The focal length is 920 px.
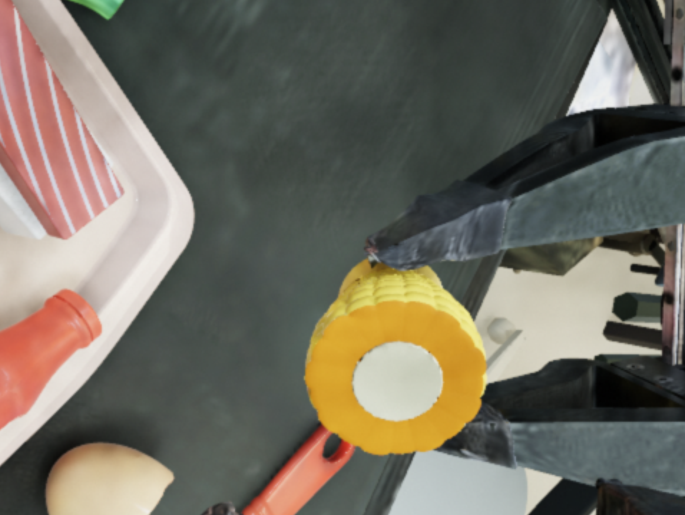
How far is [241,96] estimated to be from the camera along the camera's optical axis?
37.8 cm

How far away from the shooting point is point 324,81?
0.412 m

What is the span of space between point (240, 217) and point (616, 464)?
8.33 inches

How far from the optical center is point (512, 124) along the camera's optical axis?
1.727 ft

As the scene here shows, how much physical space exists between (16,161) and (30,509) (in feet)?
0.431

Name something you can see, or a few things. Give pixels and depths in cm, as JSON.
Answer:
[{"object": "red utensil", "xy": [298, 468], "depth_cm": 41.9}, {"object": "egg shell", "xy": [85, 507], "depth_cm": 30.9}]

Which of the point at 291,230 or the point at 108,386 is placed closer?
the point at 108,386

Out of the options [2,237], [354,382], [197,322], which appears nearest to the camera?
[354,382]

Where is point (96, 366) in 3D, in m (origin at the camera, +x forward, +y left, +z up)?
(0.328, 0.087, -0.039)

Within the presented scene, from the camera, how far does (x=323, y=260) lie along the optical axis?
16.72 inches

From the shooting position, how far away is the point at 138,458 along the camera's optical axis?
32.5 cm

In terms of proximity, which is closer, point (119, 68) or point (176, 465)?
point (119, 68)

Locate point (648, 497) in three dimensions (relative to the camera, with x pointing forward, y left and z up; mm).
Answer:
(133, -45, -35)

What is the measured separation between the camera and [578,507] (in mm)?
1290

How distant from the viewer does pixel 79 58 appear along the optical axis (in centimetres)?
30.9

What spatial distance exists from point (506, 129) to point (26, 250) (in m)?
0.297

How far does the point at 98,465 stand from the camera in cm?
31.6

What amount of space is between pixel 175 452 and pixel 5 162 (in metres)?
0.149
